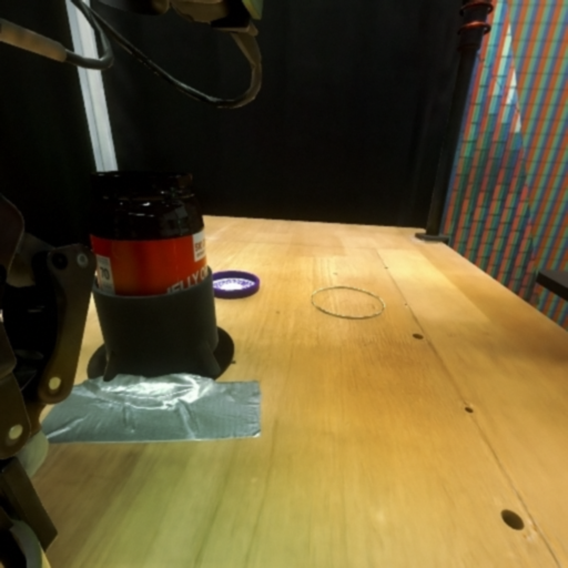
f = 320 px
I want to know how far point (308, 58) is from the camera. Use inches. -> 29.0 inches.
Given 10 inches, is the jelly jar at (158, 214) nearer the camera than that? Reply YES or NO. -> YES.
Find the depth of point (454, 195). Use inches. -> 37.4 inches.
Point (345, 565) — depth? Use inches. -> 4.9 inches.
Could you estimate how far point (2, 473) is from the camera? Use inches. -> 3.8 inches.
